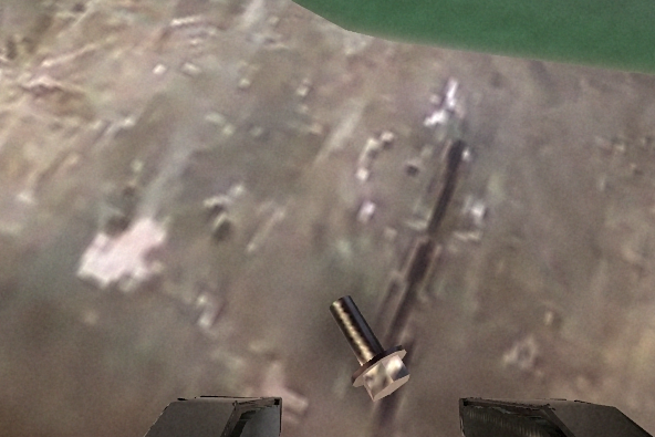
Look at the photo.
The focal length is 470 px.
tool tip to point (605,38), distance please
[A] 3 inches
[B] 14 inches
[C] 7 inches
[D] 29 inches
A
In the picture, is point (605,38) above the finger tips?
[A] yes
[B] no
A
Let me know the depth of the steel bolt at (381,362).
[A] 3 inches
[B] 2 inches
A
